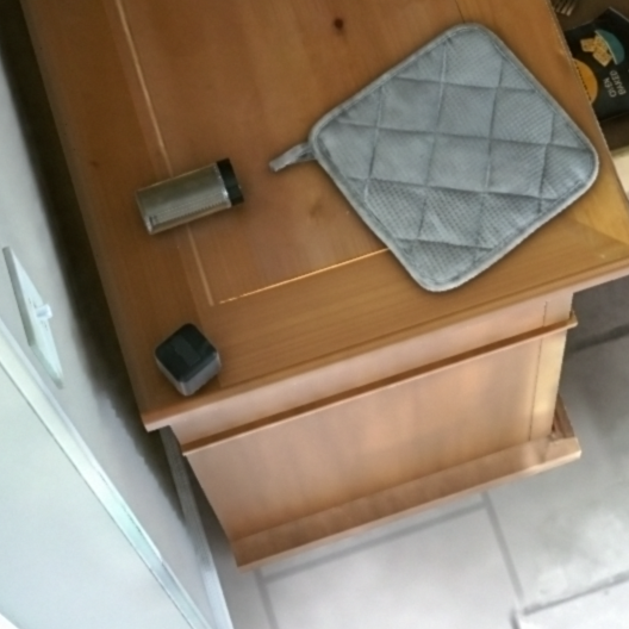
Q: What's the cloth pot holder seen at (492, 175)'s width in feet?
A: 0.7
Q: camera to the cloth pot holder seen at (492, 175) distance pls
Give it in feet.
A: 6.2
